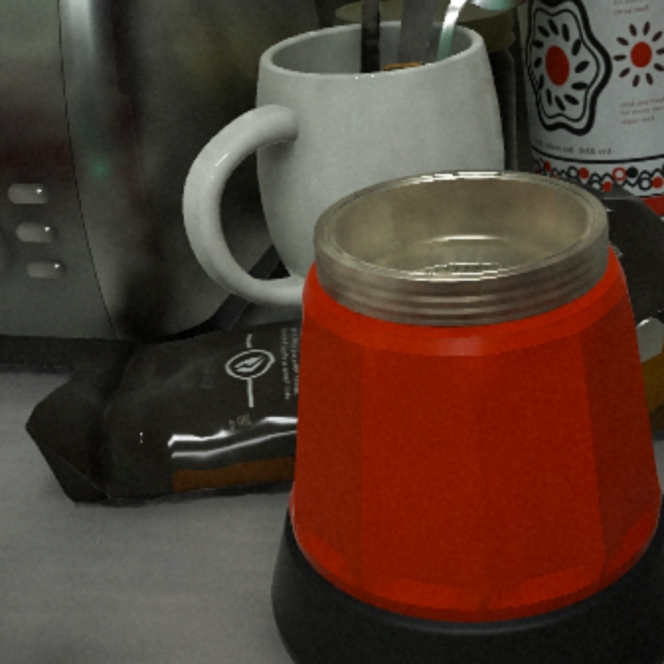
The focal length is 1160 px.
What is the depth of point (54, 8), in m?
0.40
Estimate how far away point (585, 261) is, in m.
0.26
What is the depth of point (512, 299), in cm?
25.1
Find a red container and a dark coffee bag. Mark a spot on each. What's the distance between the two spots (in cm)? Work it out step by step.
Red container: at (485, 396), depth: about 25.4 cm
Dark coffee bag: at (127, 445), depth: about 37.7 cm
Offset in the image plane: about 10.4 cm
Depth offset = 37.7 - 25.4 = 12.3 cm
Distance = sqrt(offset in the image plane^2 + depth offset^2) = sqrt(10.4^2 + 12.3^2) = 16.1 cm
